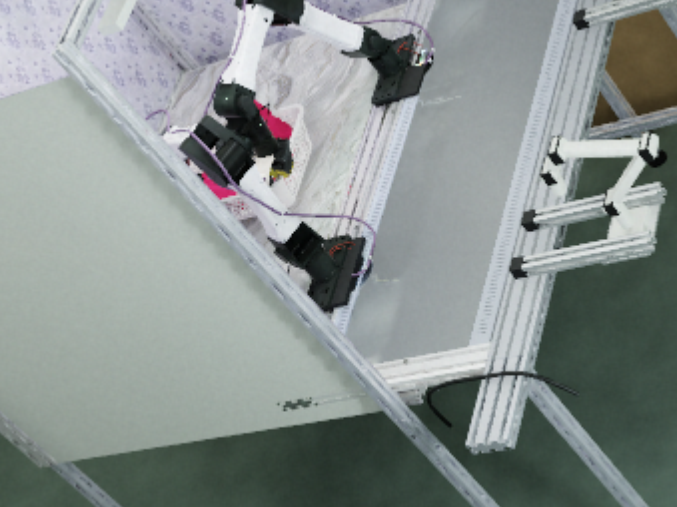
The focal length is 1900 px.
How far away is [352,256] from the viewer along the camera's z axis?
404.3 centimetres

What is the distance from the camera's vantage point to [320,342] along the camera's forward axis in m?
3.626

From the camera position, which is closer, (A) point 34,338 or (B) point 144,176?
(B) point 144,176

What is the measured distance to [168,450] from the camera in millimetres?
5327

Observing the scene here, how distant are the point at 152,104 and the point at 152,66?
0.105 m

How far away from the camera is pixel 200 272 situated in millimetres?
3599

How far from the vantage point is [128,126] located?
3260 millimetres

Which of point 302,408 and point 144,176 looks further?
point 302,408

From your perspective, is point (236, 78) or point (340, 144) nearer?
point (236, 78)

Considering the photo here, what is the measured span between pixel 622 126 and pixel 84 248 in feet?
5.552

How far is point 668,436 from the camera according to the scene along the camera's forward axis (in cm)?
431.6

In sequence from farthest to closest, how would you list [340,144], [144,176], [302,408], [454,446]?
[454,446] → [340,144] → [302,408] → [144,176]

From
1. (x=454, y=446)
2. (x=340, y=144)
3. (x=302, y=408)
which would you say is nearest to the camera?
(x=302, y=408)

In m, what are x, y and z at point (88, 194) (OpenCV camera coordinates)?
(-0.460, -0.109, 3.493)

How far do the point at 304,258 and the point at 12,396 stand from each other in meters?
0.731

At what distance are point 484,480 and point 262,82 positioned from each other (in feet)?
3.682

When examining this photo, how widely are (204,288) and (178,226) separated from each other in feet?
0.602

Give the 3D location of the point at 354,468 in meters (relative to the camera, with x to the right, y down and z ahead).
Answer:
(0.041, 0.548, 4.839)

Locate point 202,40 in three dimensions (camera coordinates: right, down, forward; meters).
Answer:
(-0.355, -0.556, 4.977)

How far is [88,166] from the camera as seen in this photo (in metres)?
3.426

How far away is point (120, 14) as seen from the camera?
3.268 m

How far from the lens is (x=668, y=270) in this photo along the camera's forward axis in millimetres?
4662

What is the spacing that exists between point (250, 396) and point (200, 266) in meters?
0.424
